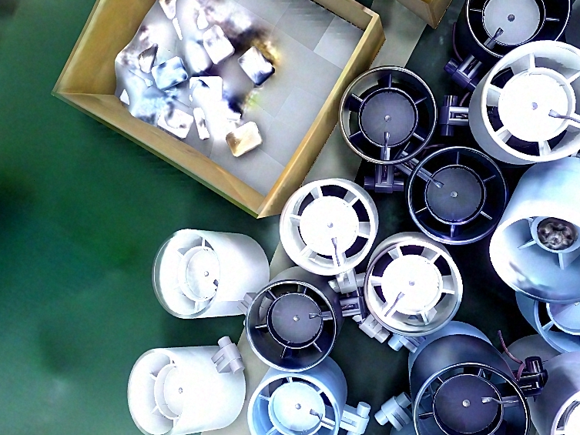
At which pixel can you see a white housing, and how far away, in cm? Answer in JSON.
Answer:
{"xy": [223, 277], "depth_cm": 39.4}

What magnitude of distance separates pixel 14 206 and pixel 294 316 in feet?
0.778

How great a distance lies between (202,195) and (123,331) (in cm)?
11.8

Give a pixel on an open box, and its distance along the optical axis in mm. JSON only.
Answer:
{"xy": [85, 71], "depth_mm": 423}

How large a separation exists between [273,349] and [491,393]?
5.39 inches

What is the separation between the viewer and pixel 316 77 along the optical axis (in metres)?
0.424

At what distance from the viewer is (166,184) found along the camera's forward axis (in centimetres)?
46.9

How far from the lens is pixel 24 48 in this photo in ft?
1.575

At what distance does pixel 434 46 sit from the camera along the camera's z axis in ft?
1.359

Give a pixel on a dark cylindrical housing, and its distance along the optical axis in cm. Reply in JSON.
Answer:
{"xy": [459, 407], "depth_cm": 33.8}

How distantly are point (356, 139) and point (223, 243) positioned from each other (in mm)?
104

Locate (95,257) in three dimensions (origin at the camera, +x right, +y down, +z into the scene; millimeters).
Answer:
(-144, 30, 482)

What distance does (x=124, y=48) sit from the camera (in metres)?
0.445

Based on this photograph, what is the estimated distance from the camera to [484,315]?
42.0 centimetres

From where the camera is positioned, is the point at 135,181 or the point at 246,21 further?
the point at 135,181

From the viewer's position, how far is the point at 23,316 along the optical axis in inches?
19.47

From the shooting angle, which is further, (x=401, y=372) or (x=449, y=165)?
(x=401, y=372)

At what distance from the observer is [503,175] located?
14.13 inches

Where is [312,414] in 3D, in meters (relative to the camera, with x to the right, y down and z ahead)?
(0.014, 0.124, 0.408)

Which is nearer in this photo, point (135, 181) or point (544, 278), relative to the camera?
point (544, 278)
